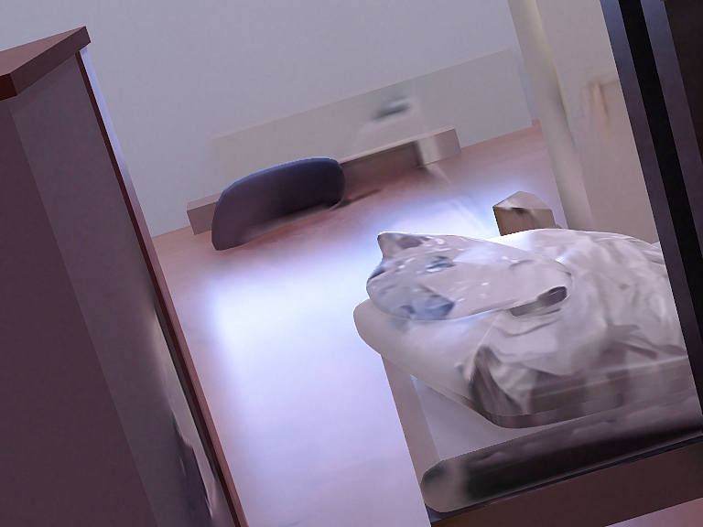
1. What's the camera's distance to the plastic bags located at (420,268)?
5.0 feet
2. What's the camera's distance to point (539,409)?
4.3 feet
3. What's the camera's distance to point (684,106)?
2.5 feet
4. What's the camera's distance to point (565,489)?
4.4 feet
